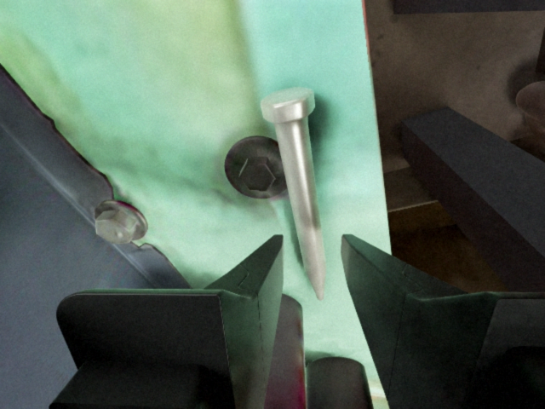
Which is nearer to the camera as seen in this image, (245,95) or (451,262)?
(245,95)

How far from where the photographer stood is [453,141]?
655 mm

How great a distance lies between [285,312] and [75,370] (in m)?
0.108

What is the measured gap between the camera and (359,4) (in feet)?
0.260

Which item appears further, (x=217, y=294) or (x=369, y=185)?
(x=369, y=185)

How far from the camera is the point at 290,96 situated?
3.28 inches

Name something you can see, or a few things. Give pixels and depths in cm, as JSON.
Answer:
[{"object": "metal bolt", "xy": [119, 217], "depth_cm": 12.8}]

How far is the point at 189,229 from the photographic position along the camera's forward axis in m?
0.141

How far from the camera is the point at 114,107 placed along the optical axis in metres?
0.103

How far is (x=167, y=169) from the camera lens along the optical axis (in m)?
0.119

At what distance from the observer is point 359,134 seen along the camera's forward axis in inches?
4.08

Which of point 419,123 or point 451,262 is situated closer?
point 451,262

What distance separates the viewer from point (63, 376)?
0.113m

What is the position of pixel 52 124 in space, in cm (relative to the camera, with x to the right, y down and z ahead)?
(-9.4, -3.4, 10.8)

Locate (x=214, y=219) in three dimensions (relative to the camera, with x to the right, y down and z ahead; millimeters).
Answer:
(-31, 8, 136)

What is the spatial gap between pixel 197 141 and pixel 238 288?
0.071 m

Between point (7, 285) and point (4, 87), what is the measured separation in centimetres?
7.8

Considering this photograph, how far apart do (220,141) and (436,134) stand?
2.574 ft
